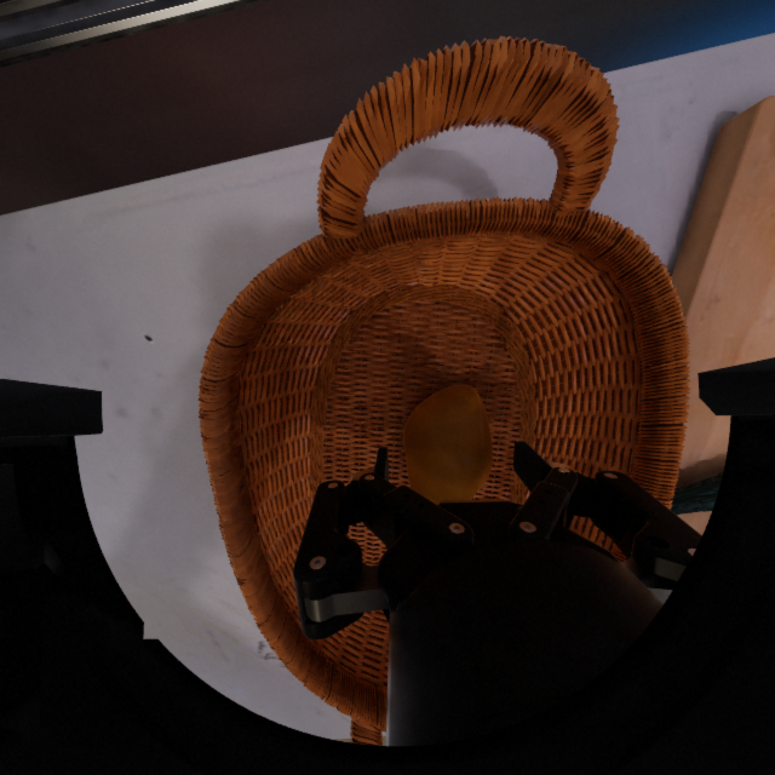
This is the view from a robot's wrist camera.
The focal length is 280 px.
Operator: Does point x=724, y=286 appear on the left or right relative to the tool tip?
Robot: Right, as far as I can tell.
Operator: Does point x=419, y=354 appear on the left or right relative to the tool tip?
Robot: Left, as far as I can tell.
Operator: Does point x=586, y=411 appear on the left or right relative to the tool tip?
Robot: Right, as far as I can tell.
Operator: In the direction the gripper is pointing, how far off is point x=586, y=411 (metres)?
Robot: Point x=586, y=411 is 0.010 metres ahead.
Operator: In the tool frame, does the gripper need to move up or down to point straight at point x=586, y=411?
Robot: It's up.
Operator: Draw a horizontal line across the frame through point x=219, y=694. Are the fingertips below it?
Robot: No.
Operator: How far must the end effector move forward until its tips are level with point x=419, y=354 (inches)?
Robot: Close to 1.2 inches.
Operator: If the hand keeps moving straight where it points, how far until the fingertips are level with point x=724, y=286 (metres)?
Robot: 0.016 metres more.
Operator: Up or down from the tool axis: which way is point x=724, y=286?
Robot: It's up in the gripper's frame.
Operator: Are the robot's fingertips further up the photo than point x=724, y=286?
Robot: No.
